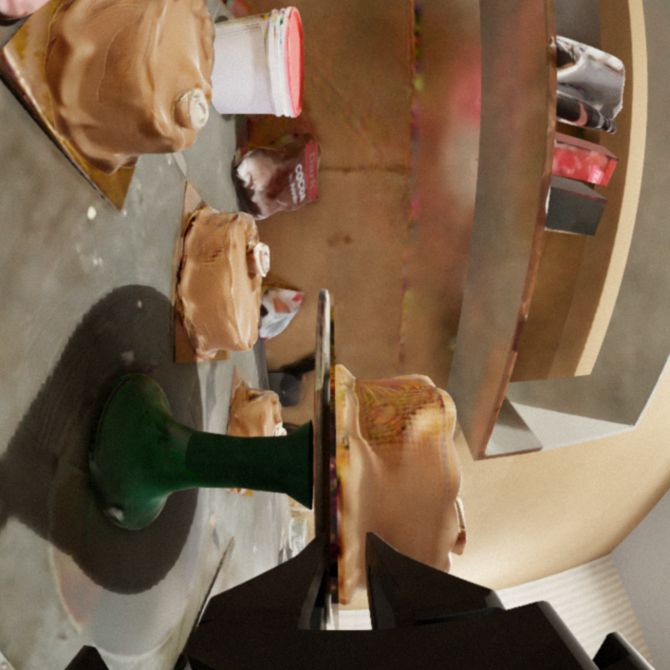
How far must you still advance to be level with the spot at pixel x=169, y=487? Use mm. Tell me briefly.
The spot at pixel x=169, y=487: 118 millimeters.
How much up or down, in gripper terms, separates the jaws' aim from the spot at pixel x=158, y=102? Use mm. Tell me briefly.
Just 218 millimeters up.
I want to know the distance between the gripper fingertips and the spot at pixel x=214, y=339. Use mm. Tell me briefly.
The fingertips are 335 millimeters from the spot at pixel x=214, y=339.
How far ahead of your fingertips is the spot at pixel x=158, y=102, counting only the way the gripper faces? Use mm. Tell me briefly.
The spot at pixel x=158, y=102: 48 millimeters.
Is the spot at pixel x=169, y=487 leftward or rightward of the gripper? Tell me briefly.
Hmm, left.
